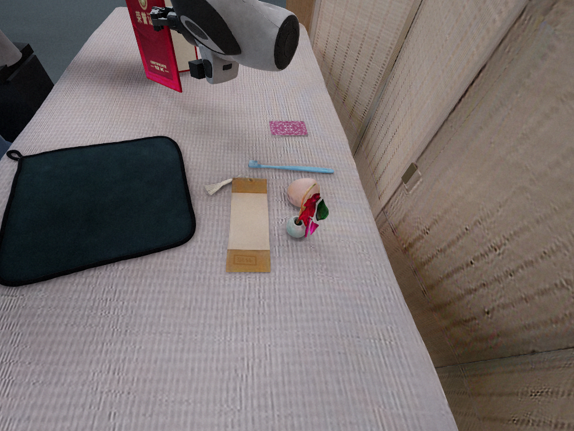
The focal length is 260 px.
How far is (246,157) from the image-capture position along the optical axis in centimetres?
59.1

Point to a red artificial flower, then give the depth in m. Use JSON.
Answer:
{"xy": [305, 209], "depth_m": 0.426}

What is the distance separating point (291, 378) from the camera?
357 mm

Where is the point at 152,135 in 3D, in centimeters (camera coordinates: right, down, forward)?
(-31.0, -18.3, 59.3)

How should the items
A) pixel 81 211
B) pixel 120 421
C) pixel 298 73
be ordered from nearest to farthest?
pixel 120 421 < pixel 81 211 < pixel 298 73

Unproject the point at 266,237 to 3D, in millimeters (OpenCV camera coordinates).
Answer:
(-39, 40, 475)

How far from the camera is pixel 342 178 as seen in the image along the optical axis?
59.0 cm

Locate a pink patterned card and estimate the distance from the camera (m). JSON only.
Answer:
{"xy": [274, 131], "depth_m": 0.652}

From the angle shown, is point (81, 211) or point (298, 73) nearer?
point (81, 211)

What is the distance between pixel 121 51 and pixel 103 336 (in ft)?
2.742

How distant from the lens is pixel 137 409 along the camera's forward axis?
0.317 meters

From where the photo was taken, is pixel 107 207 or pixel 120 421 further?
pixel 107 207

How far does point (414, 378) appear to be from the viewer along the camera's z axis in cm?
37.7

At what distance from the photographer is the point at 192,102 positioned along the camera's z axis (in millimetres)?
683

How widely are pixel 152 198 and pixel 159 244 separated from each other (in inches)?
4.14

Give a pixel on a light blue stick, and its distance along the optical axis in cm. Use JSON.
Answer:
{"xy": [252, 164], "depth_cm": 56.7}

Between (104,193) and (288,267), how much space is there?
372mm

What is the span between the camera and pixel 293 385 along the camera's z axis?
1.156 ft

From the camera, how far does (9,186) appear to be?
0.471 m
